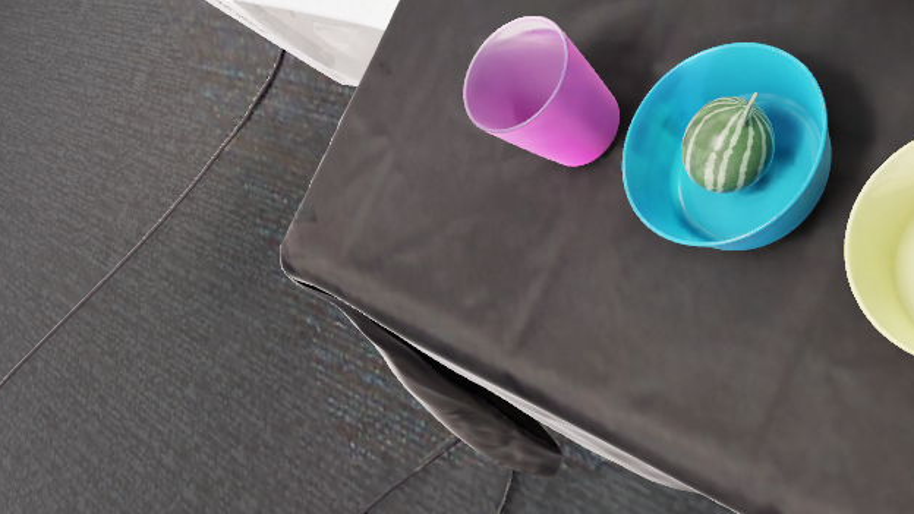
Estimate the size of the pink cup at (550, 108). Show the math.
Actual size ≈ 10.3 cm
Edges: (484, 42), (598, 156)
Size in the image = √((598 - 484)² + (156 - 42)²) = 161 px
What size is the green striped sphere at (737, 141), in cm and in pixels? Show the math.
Actual size ≈ 5.0 cm
Edges: (682, 160), (773, 130)
Size in the image = √((773 - 682)² + (160 - 130)²) = 96 px
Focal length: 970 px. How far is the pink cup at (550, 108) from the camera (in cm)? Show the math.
Depth = focal length · actual size / size in the image = 970 · 10.3 / 161 = 62.1 cm
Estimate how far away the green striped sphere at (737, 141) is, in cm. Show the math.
Depth = focal length · actual size / size in the image = 970 · 5.0 / 96 = 50.5 cm
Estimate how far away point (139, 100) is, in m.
2.234
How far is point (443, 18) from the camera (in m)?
0.784
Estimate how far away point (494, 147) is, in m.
0.698
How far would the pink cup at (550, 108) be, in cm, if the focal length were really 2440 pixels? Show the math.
Depth = focal length · actual size / size in the image = 2440 · 10.3 / 161 = 156.1 cm
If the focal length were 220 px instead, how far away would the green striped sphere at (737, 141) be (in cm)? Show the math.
Depth = focal length · actual size / size in the image = 220 · 5.0 / 96 = 11.5 cm
